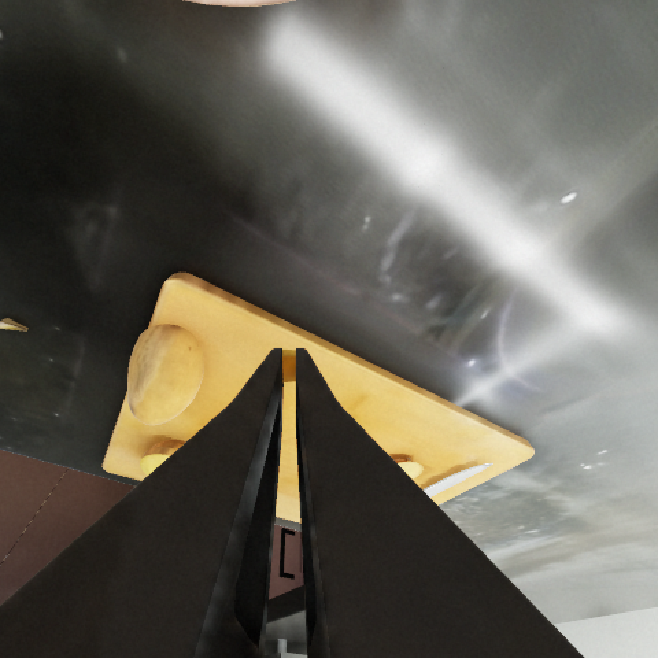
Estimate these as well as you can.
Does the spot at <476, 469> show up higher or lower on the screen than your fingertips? lower
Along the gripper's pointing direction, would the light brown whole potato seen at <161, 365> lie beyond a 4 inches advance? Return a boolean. false
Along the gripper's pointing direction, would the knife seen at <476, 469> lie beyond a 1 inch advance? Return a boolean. true
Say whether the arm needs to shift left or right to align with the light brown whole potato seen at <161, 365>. left
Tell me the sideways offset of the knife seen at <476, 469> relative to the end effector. right: 162 millimetres
